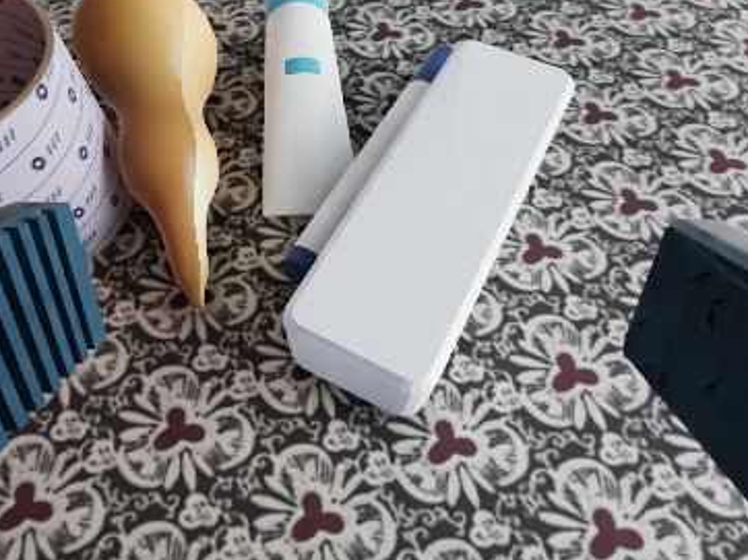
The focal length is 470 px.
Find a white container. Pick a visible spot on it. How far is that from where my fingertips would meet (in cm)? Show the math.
Where the fingertips would meet: pixel (357, 282), depth ≈ 7.6 cm
White container: pixel (319, 145), depth ≈ 18.4 cm
Forward = object depth − fingertip depth = 18.4 − 7.6 = 10.8 cm
Right of the fingertips ≈ -1.2 cm
Down from the fingertips ≈ -6.3 cm
Total distance = √(forward² + right² + down²) = √(10.8² + (-1.2)² + (-6.3)²) = 12.6 cm
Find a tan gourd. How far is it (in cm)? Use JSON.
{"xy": [143, 67], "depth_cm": 16.3}
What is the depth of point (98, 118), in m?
0.16
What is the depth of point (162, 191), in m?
0.16
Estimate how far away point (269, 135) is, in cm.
18.6
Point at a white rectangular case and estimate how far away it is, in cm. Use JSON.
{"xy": [494, 116], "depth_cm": 16.6}
